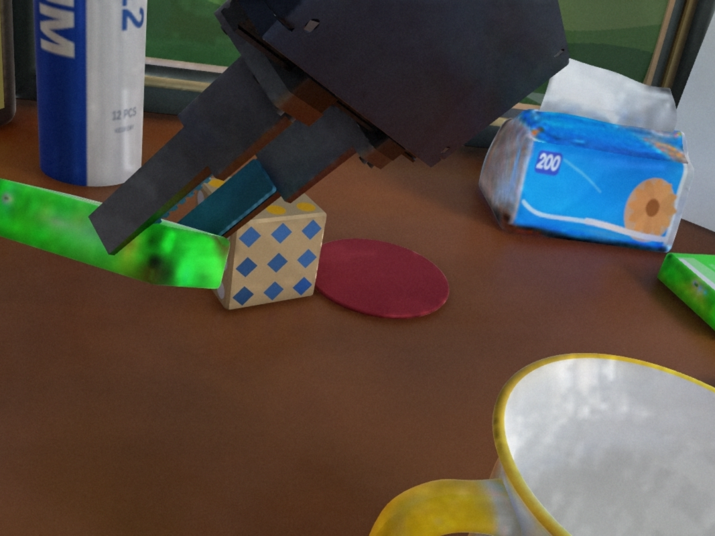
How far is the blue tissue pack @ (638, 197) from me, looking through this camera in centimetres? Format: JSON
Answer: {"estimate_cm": 54.0}
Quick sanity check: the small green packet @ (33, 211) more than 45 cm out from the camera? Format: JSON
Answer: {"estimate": false}
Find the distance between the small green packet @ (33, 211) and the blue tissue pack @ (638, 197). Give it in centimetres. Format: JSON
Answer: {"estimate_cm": 43.4}
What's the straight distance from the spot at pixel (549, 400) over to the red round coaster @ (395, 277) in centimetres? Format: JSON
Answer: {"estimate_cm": 21.4}
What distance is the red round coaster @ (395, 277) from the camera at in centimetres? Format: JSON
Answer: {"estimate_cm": 44.4}
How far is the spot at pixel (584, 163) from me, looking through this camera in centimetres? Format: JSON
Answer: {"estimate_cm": 52.4}
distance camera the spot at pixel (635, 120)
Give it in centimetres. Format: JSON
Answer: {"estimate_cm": 54.4}
